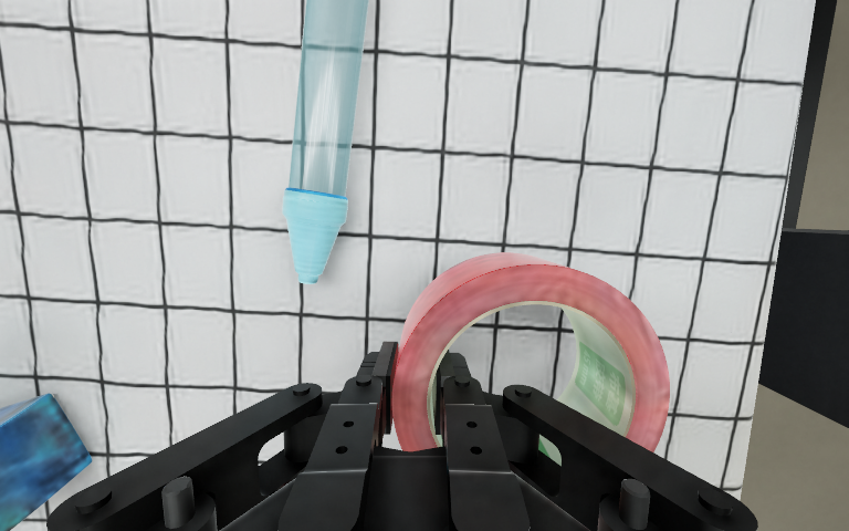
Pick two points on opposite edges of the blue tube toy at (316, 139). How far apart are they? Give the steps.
True span: about 2.6 cm
Edges: (293, 137), (351, 143)
Span in the image = sqrt((351 - 293)^2 + (143 - 137)^2) = 58 px
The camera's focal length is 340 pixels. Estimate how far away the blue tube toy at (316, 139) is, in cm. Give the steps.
Depth = focal length * true span / span in the image = 340 * 2.6 / 58 = 15.2 cm
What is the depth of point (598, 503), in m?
0.078
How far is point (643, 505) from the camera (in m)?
0.067
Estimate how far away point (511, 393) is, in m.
0.105
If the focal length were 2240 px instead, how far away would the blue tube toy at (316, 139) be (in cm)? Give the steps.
Depth = focal length * true span / span in the image = 2240 * 2.6 / 58 = 100.4 cm
